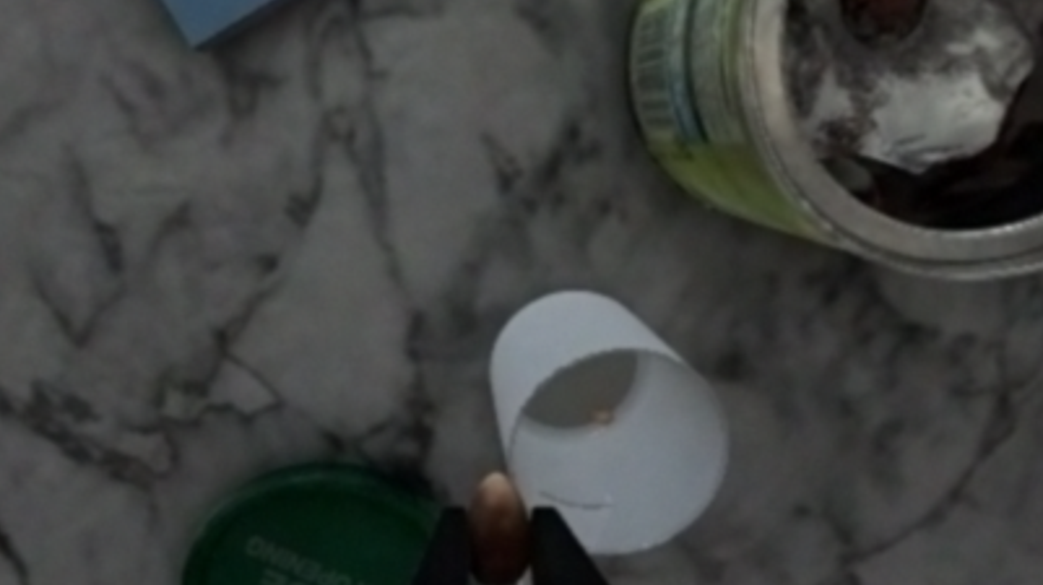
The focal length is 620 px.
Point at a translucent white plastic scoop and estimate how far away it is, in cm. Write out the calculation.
Pixel: (534, 383)
Edges: (499, 332), (691, 524)
Span in the image = sqrt((691 - 499)^2 + (524 - 332)^2) = 272 px
Real span ≈ 6.1 cm
Depth = focal length * real span / span in the image = 620 * 6.1 / 272 = 13.9 cm
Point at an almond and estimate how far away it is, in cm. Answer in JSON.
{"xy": [508, 557], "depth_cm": 10.9}
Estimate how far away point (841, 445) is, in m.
0.18
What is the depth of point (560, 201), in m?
0.17
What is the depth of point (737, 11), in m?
0.10
